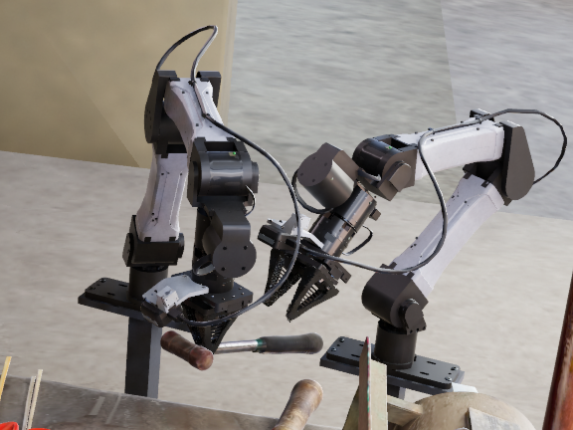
What depth does the camera see the wooden club seen at (310, 395) at? Round it. Say it as you would aloud. -> Six feet
does the small hammer seen at (278, 344) sit closer to the lens than the surface at (484, 358) does
Reply YES or NO. -> YES
Out of the surface at (413, 424) and the surface at (474, 182), which is closer in? -> The surface at (413, 424)
Estimate how far from the lens the surface at (450, 366) is. Round it. Say it as you would aloud. -> Seven feet
Find the depth of the surface at (178, 362). Round it. Say it as you would aloud. -> Nine feet
i need the depth for the surface at (458, 160)
Round it. Say it as you would aloud. -> Seven feet
From the camera's point of view, is the surface at (164, 355) more than 20 feet away? Reply YES or NO. -> NO
